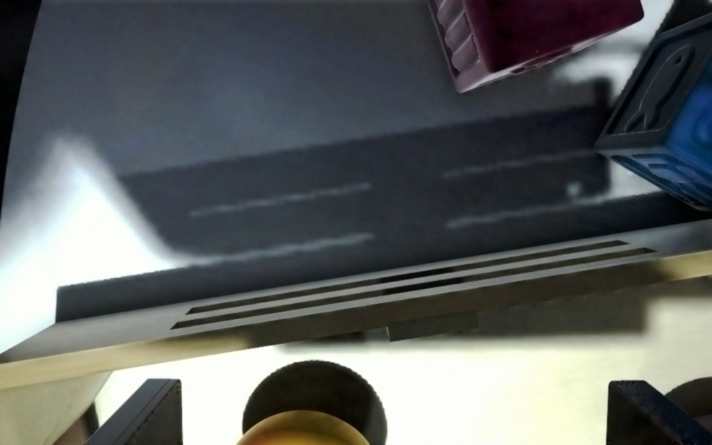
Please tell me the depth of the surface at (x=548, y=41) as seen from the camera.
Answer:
About 182mm
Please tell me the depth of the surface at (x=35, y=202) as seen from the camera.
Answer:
About 235mm
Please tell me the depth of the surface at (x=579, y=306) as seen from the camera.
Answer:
About 239mm
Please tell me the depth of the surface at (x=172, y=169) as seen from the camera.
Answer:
About 235mm
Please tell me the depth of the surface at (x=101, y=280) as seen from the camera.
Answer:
About 239mm
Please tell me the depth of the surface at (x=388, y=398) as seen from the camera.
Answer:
About 241mm
